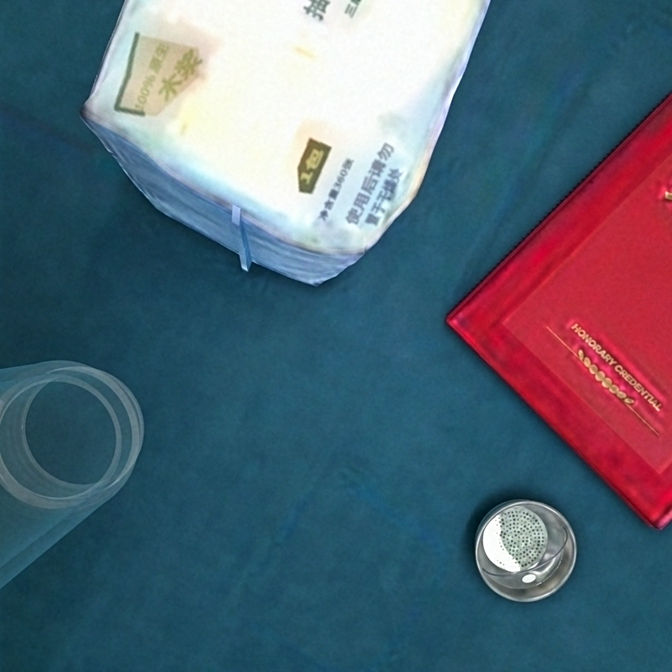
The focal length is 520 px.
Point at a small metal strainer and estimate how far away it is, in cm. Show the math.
Pixel: (523, 545)
Edges: (474, 550), (576, 550)
Size in pixels = 576 - 474 = 102 px
Actual size ~ 5.2 cm
Depth = focal length * actual size / size in pixels = 520 * 5.2 / 102 = 26.5 cm
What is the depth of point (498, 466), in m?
0.27
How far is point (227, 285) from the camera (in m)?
0.27
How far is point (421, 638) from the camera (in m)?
0.28
